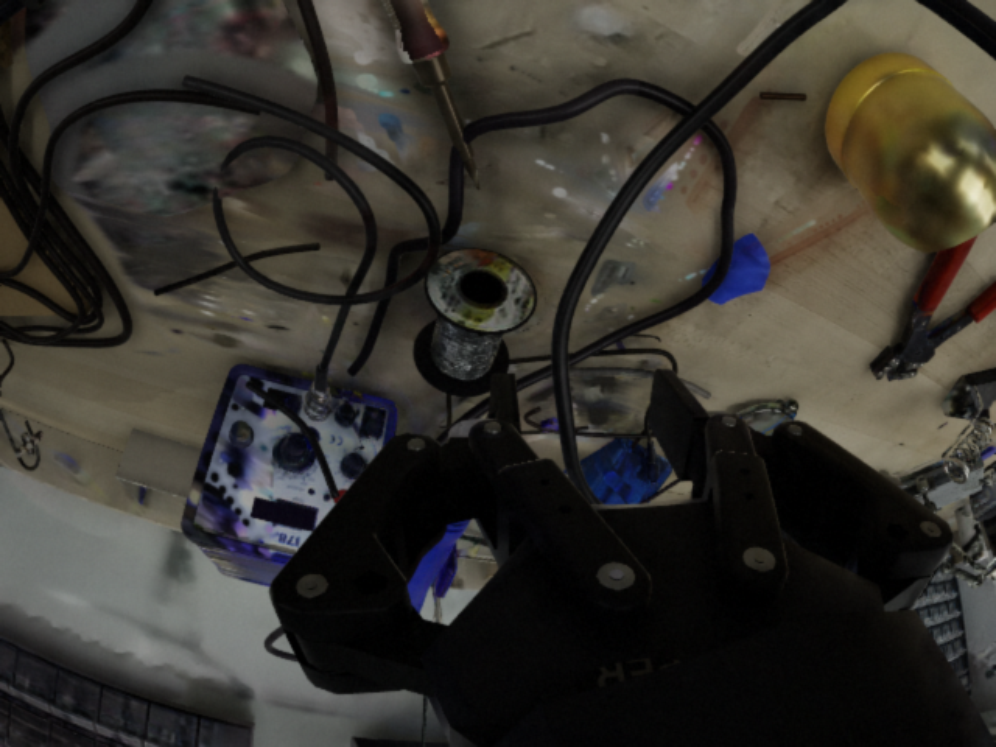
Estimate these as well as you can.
Query: How much more forward travel do the fingers need to be level with the soldering stand at x=982, y=386?
Result: 9.9 cm
Query: how much do we shift the wrist sideways to center the fingers on point x=336, y=213
Result: 10.5 cm left
Query: Report the horizontal and vertical correction that brings the gripper in line with the red handled pliers.
Result: 22.1 cm right, then 5.0 cm up
Query: With a tolerance of 3 cm, is the gripper pointed at the solder wire spool? Reply YES or NO.
Result: NO
Query: how far left-right is the soldering stand at x=982, y=386 relative to the hand
Result: 38.5 cm right
Query: Relative to where the hand is now, is the soldering iron at x=417, y=36 left or right?
Result: left
